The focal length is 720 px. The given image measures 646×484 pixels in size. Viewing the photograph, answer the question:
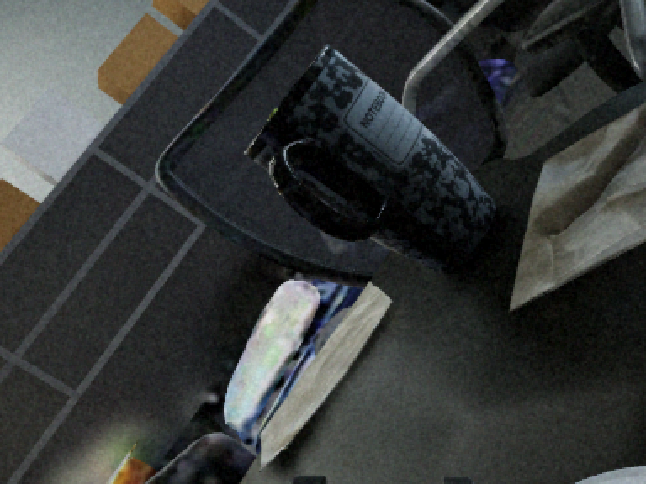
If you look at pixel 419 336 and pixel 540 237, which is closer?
pixel 540 237

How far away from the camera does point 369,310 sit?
0.590 metres

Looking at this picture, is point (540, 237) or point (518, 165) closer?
point (540, 237)

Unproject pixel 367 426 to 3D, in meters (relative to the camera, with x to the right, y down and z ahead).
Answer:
(0.028, 0.114, 0.450)

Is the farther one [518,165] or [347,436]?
[518,165]

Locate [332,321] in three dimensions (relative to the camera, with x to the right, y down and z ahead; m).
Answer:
(0.014, 0.112, 1.016)

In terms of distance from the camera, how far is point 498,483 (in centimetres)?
29.1

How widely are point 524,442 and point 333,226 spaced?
16.1cm

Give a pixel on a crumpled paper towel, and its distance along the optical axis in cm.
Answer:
[606,178], 35.8 cm

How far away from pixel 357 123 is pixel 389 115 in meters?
0.024

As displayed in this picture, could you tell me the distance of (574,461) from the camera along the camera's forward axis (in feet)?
0.846

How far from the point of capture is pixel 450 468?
0.333 m

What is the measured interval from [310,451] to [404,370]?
0.106m

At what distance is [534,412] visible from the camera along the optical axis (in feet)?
0.984

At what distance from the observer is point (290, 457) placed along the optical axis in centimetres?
54.1

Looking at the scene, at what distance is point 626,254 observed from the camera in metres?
0.311

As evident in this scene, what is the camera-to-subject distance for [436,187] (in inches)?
17.42

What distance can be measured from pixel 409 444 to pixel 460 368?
4.8 centimetres
